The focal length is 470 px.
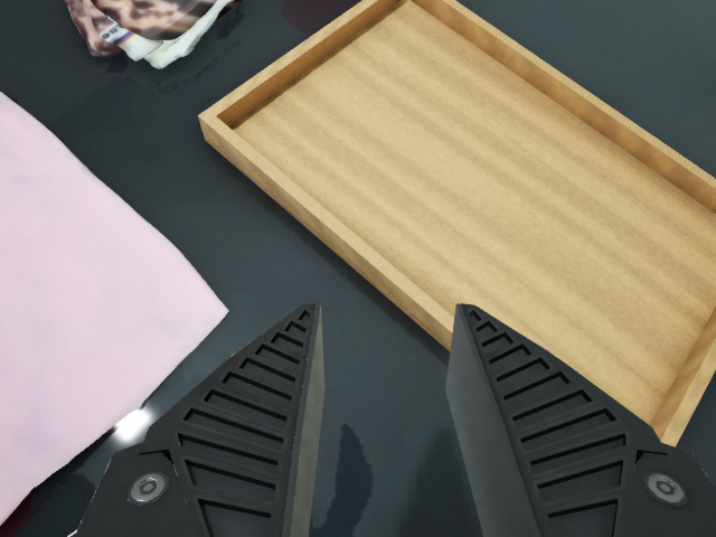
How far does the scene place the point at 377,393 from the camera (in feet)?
0.889

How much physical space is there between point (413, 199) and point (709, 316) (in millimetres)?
208

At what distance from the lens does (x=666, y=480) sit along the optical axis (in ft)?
0.227

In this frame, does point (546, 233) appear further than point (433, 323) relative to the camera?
Yes

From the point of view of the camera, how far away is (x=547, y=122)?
35.4 centimetres

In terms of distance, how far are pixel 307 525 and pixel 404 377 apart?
0.643ft

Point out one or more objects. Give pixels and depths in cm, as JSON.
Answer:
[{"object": "wooden tray wall", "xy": [323, 218], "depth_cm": 28.3}]

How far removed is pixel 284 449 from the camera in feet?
0.242

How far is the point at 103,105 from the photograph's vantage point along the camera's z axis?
327 millimetres

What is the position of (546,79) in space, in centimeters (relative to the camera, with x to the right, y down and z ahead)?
(14.4, -14.4, 35.6)

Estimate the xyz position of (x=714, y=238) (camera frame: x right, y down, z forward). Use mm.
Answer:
(251, -21, 329)

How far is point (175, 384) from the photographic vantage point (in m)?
0.261

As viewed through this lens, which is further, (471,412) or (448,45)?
(448,45)

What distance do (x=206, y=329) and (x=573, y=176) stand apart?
273 millimetres

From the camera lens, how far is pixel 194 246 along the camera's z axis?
294 mm

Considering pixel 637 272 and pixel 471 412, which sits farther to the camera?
pixel 637 272

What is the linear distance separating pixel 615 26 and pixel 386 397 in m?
0.391

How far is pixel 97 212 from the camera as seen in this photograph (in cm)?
29.5
